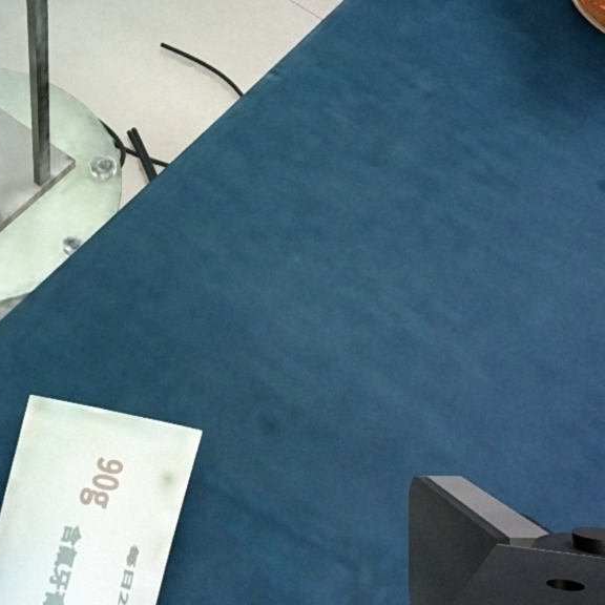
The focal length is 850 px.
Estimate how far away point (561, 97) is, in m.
0.364
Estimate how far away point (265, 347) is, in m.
0.279
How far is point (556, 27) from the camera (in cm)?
38.8
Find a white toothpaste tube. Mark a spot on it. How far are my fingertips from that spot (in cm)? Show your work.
Where the fingertips would meet: at (193, 543), depth ≈ 12.9 cm
White toothpaste tube: at (107, 507), depth ≈ 23.5 cm
Ahead = object depth - fingertip depth = 23.5 - 12.9 = 10.6 cm
Right of the fingertips ≈ -2.5 cm
Down from the fingertips ≈ 2.0 cm
Total distance = √(ahead² + right² + down²) = √(10.6² + (-2.5)² + 2.0²) = 11.1 cm
